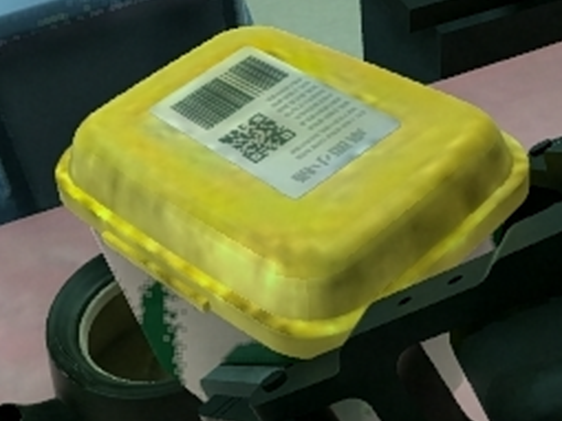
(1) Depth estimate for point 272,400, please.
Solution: 6.0 inches from the camera.
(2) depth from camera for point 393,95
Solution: About 7.5 inches.
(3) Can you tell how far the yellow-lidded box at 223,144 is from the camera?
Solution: Looks like 7.3 inches.
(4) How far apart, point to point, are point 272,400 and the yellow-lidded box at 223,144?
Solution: Looks like 2.3 inches.
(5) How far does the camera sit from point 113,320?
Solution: It's about 14.8 inches away.
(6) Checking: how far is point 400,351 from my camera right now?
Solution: It's 5.5 inches away.
